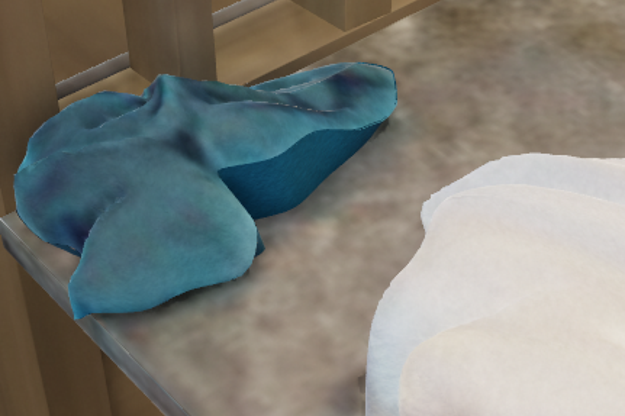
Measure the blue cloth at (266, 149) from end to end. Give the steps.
Physical span ≈ 17.4 cm
Edges: (33, 232), (397, 104)
Span in pixels = √((397 - 33)² + (232 - 104)²) = 386 px
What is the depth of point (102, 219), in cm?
55.9
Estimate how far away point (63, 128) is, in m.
0.569
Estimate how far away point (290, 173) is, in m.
0.604
